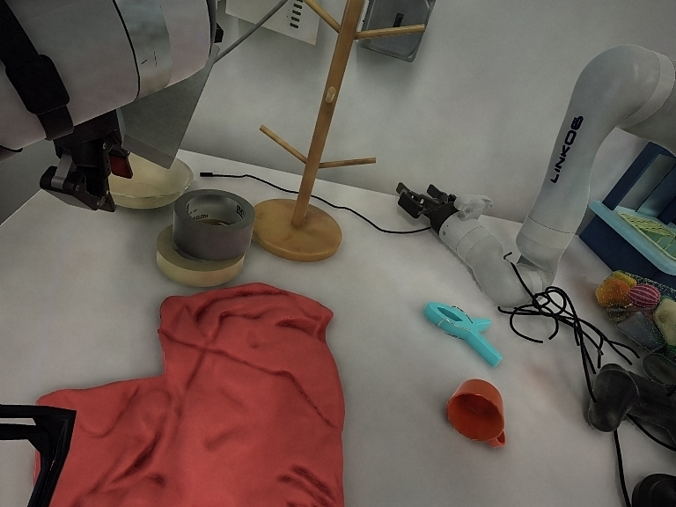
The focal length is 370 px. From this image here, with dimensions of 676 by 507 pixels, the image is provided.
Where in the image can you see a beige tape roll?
[202,271]

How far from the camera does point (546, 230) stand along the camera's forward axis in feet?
1.803

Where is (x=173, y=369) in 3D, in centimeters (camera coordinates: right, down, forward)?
(-15.6, 11.0, 35.1)

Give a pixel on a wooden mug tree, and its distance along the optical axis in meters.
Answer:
(319,235), 0.617 meters

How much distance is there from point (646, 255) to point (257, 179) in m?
0.812

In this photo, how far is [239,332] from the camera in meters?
0.396

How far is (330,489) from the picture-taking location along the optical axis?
30.4 cm

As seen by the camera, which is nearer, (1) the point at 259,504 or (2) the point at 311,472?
(1) the point at 259,504

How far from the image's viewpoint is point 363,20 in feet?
2.039

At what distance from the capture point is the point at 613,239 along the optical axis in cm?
87.8

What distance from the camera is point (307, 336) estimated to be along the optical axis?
1.445 feet

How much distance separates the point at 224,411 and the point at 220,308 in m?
0.130

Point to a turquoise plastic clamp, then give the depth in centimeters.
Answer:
(462, 327), 52.7 centimeters

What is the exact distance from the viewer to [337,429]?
34.6 centimetres

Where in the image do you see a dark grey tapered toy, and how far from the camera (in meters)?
(635, 323), 0.632 meters

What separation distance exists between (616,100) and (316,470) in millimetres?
531

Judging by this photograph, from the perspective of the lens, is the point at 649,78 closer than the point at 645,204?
Yes

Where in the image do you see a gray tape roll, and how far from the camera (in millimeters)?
[226, 240], 469 millimeters

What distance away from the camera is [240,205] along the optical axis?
519 mm

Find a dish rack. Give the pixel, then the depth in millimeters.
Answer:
(635, 224), 852 millimeters

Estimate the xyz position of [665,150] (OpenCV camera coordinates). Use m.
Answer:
(0.709, -0.222, 0.802)

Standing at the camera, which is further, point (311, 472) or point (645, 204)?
point (645, 204)

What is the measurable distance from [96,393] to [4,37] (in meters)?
0.296
